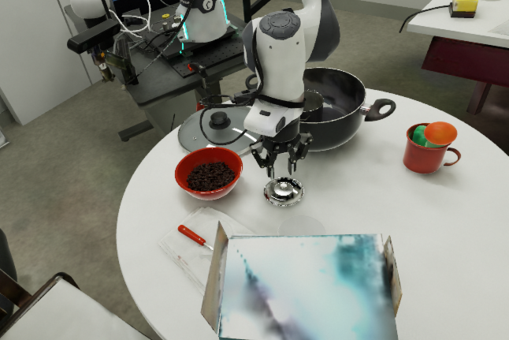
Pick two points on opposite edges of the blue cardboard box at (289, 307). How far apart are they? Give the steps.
Physical size ≈ 25.7 cm
Edge pixels: (202, 300), (396, 316)
Size in the image = √((396 − 202)² + (316 − 300)²) = 195 px
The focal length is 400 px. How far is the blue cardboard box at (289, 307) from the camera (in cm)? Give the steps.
Depth = focal length × physical size ÷ size in the image = 400 × 25.7 ÷ 195 = 52.7 cm
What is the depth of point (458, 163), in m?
0.907
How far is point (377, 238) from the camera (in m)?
0.587
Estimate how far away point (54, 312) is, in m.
0.967
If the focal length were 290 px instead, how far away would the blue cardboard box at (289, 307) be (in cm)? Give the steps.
Depth = focal length × physical size ÷ size in the image = 290 × 25.7 ÷ 195 = 38.2 cm
